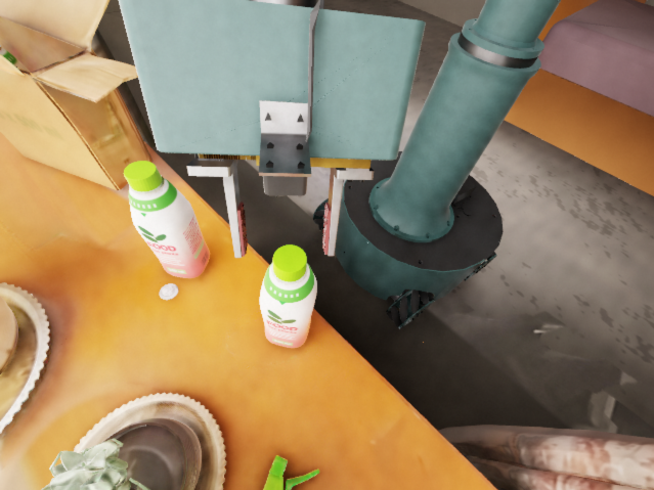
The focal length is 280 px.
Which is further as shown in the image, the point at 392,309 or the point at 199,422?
the point at 392,309

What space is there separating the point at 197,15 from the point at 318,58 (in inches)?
2.39

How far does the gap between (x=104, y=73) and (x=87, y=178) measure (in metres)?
0.24

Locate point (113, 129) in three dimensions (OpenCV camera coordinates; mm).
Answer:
(-344, -187, 454)

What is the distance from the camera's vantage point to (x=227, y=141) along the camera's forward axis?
0.544 ft

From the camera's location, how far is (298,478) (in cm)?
29.6

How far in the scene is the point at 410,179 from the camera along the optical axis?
0.67 metres

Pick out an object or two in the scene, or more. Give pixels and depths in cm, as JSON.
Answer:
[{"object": "green spray nozzle", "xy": [273, 481], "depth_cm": 28.8}, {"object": "green cap", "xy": [282, 260], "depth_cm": 25.0}]

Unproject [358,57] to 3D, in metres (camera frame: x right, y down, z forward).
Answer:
(0.017, -0.102, 0.153)

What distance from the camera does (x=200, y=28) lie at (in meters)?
0.14

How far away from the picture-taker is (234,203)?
198 mm

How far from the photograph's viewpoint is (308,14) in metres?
0.14

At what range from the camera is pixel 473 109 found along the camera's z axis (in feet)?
1.66

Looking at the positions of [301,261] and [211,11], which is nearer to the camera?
[211,11]

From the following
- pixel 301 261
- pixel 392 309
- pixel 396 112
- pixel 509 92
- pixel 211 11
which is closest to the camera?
pixel 211 11

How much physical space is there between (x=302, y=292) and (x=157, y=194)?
192 mm

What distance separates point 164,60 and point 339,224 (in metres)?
0.74

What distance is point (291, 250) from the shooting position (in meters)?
0.26
